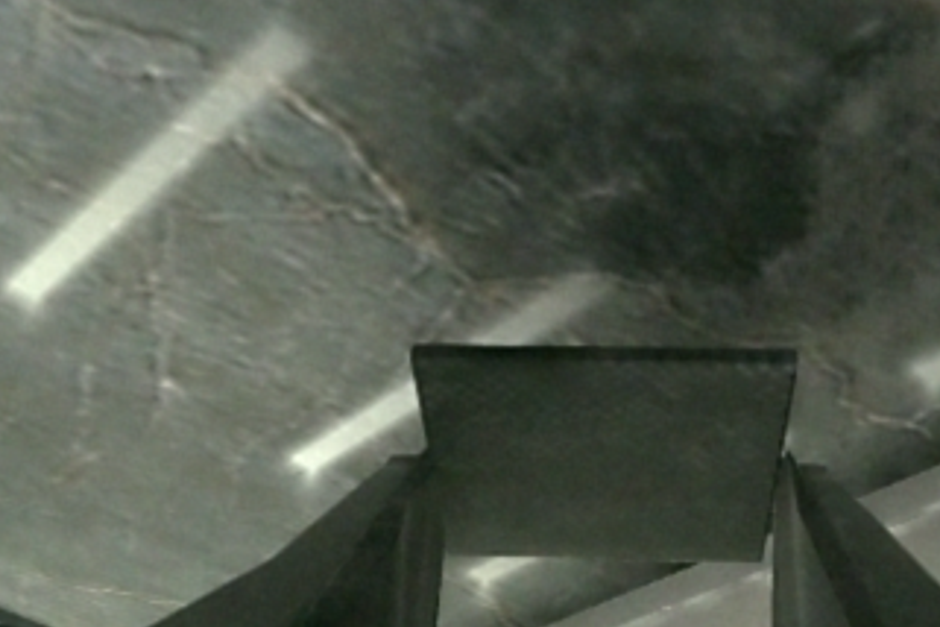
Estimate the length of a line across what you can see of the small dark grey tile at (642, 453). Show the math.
Actual span ≈ 3.6 cm
Edges: (428, 450), (781, 455)
Apparent span = sqrt((781 - 428)^2 + (455 - 450)^2) = 353 px
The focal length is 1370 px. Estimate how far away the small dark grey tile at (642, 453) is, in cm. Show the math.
Distance = focal length * actual span / apparent span = 1370 * 3.6 / 353 = 14.0 cm
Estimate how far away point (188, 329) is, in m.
0.16
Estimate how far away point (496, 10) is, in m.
0.12
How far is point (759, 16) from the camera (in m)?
0.12
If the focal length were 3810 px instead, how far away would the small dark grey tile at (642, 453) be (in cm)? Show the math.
Distance = focal length * actual span / apparent span = 3810 * 3.6 / 353 = 38.9 cm
